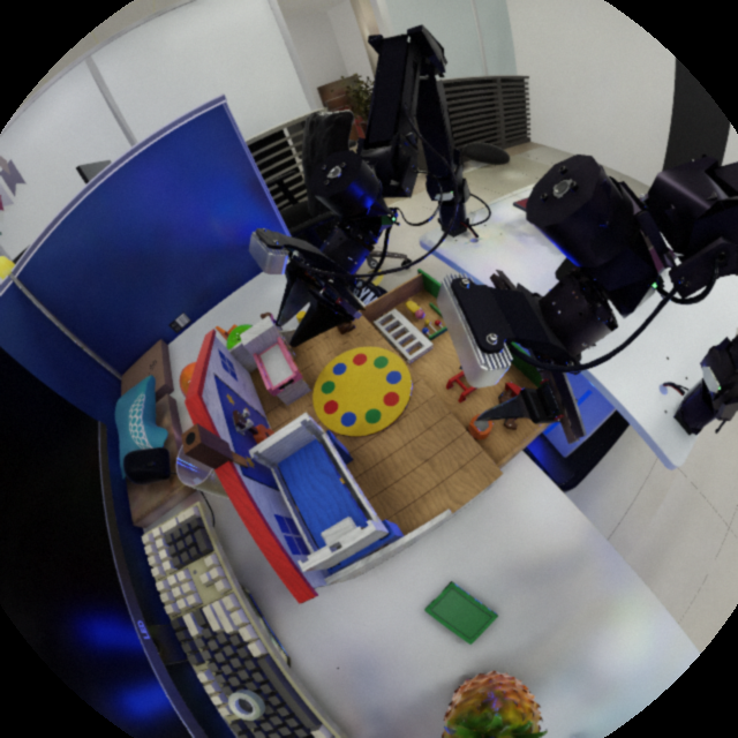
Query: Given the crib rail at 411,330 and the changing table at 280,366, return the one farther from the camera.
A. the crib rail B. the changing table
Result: A.
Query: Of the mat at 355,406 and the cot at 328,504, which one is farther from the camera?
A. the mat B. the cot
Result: A.
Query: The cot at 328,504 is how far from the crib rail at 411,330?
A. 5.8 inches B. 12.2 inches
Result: B.
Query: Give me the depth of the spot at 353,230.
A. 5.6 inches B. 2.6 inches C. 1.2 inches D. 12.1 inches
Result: D.
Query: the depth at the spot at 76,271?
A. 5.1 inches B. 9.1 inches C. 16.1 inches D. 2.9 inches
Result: C.
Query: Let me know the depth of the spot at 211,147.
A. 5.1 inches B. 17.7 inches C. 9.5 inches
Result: B.
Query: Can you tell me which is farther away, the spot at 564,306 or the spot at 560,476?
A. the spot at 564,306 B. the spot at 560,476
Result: B.
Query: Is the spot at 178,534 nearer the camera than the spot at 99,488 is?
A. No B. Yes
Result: A.
